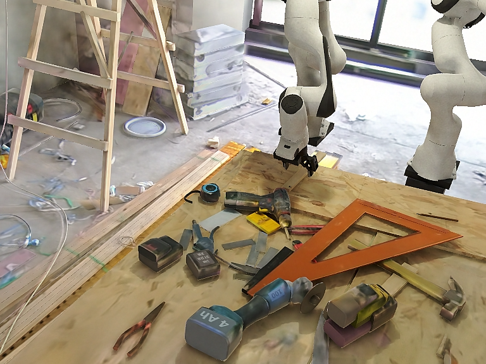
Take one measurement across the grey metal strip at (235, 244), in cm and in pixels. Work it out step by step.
True size ~ 9.9 cm
Edges: (222, 247), (253, 241)
Size in pixels = sqrt((253 - 222)**2 + (247 - 241)**2) = 32 px
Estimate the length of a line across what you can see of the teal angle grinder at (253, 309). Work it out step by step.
True size ~ 34.7 cm
Edges: (191, 346), (308, 278)
Size in pixels = sqrt((308 - 191)**2 + (346 - 278)**2) = 135 px
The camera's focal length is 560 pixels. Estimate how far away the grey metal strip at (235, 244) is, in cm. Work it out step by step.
Depth = focal length * true size / size in pixels = 560 * 9.9 / 32 = 173.2 cm
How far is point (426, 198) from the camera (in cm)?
193.9
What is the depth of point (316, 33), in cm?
175.7
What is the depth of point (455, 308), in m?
1.463
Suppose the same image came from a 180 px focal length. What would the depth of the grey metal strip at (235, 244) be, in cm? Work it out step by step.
Depth = focal length * true size / size in pixels = 180 * 9.9 / 32 = 55.7 cm
